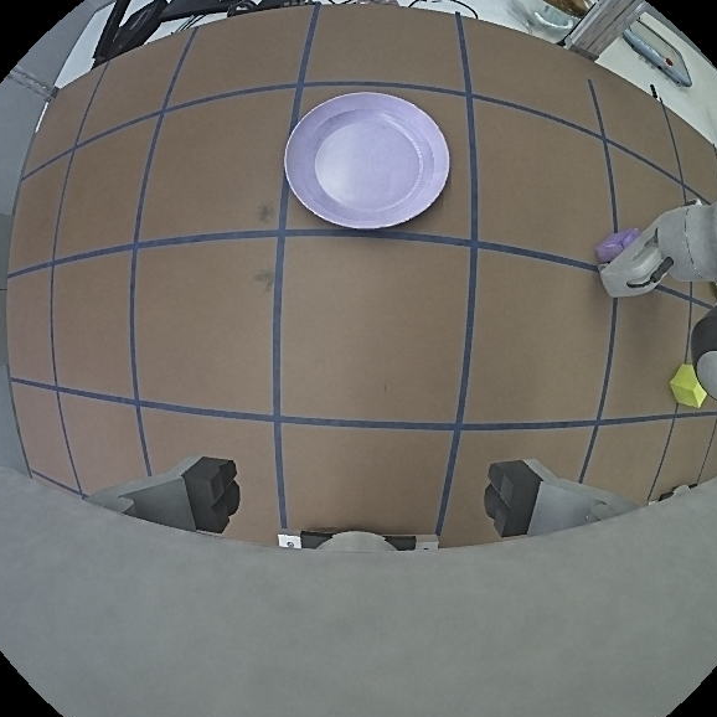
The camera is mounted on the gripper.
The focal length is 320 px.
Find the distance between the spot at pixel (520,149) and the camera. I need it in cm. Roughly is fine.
35
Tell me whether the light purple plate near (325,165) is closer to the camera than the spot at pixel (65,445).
Yep
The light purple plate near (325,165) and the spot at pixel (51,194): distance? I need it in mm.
584
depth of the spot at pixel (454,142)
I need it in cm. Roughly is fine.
35
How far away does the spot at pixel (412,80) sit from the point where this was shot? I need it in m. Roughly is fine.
0.34
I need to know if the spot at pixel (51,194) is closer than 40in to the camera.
Yep
